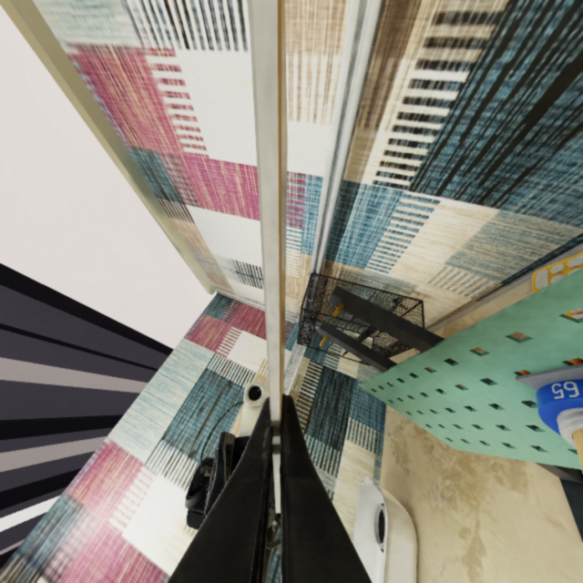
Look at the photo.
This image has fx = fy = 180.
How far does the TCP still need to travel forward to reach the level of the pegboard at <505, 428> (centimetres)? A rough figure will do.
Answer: 6cm
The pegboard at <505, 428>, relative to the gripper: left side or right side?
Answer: right
